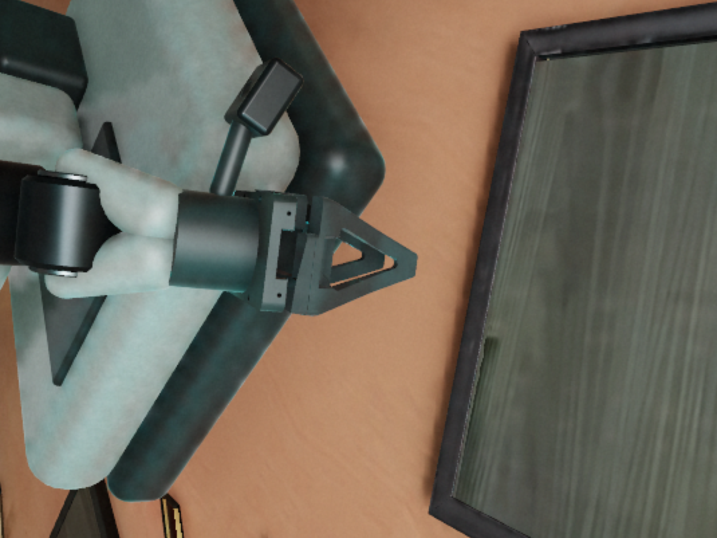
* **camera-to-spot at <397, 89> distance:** 709 mm.
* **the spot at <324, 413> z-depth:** 727 mm.
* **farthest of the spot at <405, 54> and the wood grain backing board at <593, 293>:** The spot at <405, 54>.
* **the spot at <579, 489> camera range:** 478 mm.
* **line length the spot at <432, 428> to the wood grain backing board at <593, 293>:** 186 mm.
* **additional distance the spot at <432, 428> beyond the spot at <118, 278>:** 164 mm.
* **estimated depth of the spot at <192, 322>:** 678 mm.
